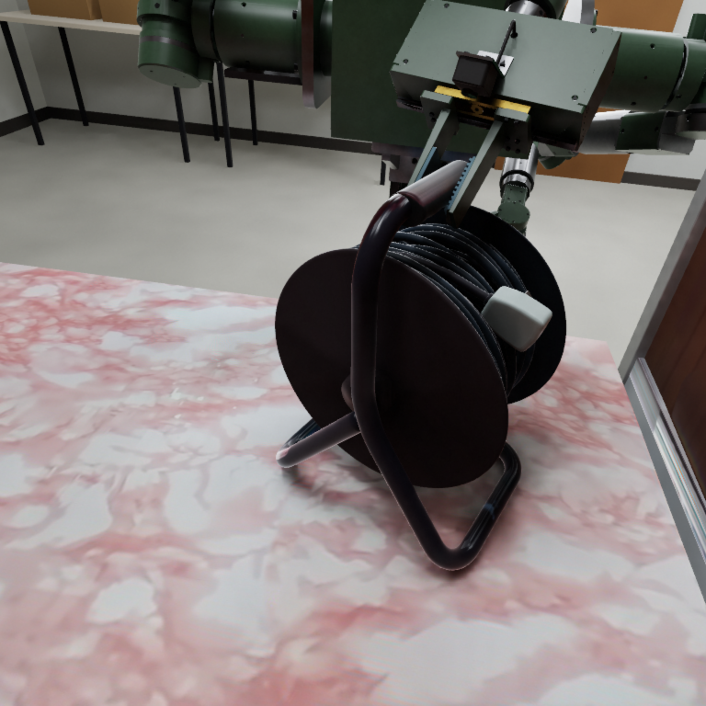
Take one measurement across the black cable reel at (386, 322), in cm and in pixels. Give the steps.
Physical size ≈ 19.6 cm
Edge pixels: (299, 267), (512, 402)
Size in the image = √((512 - 299)² + (402 - 267)²) = 252 px
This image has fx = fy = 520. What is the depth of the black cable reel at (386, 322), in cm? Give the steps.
Distance from the camera = focal length · physical size / size in the image = 520 · 19.6 / 252 = 40.4 cm
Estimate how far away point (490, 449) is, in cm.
40.4
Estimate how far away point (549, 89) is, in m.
0.37
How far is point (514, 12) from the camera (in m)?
0.39
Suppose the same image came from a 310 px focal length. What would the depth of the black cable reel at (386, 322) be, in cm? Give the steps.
Distance from the camera = focal length · physical size / size in the image = 310 · 19.6 / 252 = 24.1 cm
